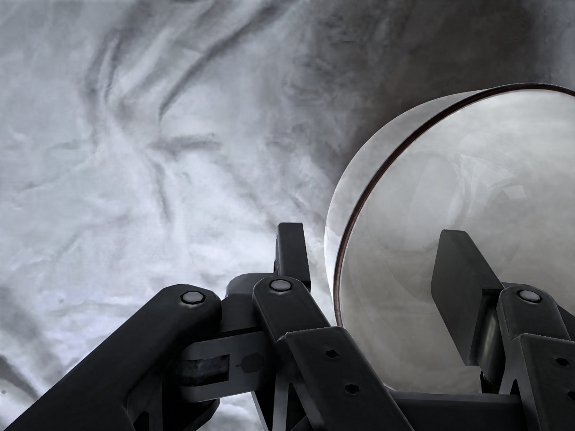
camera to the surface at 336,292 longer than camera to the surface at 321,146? no
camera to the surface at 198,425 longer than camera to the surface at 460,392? no
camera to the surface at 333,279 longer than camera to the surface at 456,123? no
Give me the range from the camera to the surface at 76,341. Around 22 centimetres.
